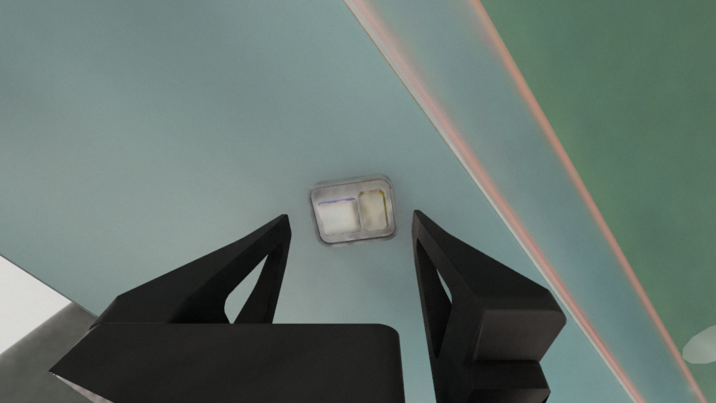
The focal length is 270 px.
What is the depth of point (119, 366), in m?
0.056
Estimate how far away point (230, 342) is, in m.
0.058
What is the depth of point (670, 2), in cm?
11.5
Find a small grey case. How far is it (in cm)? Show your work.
Position in the image: (335, 206)
Edges: (311, 215), (395, 205)
Size in pixels = √((395 - 311)² + (215 - 205)²) = 85 px
Actual size ≈ 4.4 cm
Depth = focal length × actual size / size in pixels = 270 × 4.4 / 85 = 14.0 cm
